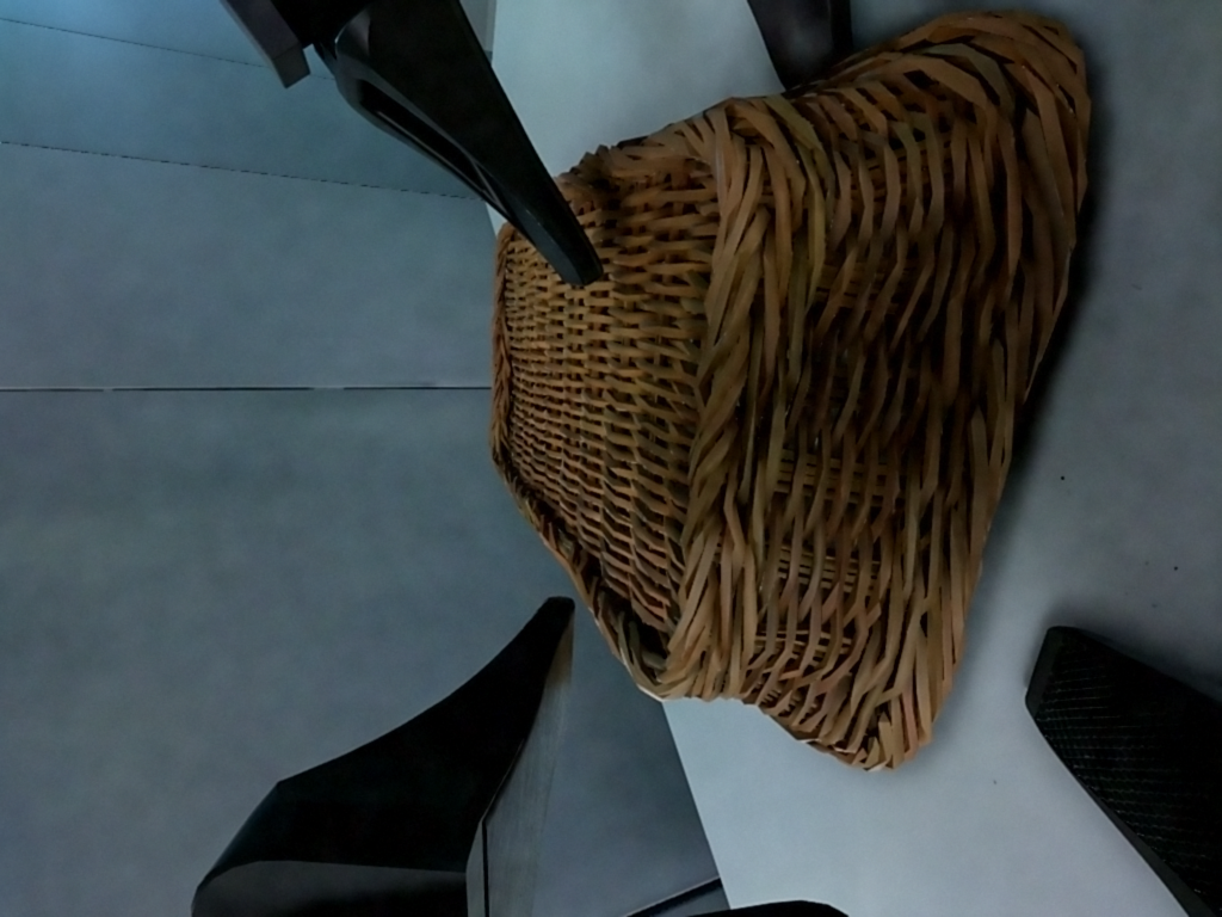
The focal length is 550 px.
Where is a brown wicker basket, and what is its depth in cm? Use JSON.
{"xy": [654, 595], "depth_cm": 16.3}
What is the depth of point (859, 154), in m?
0.109
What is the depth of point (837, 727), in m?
0.143
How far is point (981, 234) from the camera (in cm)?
10.8
